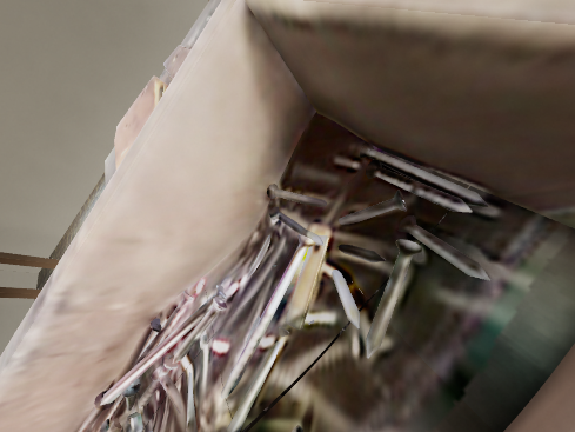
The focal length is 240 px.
What's the distance from my viewpoint to pixel (268, 233)? A rough figure will do.
approximately 12 cm

camera to pixel (188, 276) distance pls
A rough figure will do.
approximately 12 cm

What's the camera's distance to the metal fasteners at (186, 324)? A rough figure will do.
approximately 10 cm

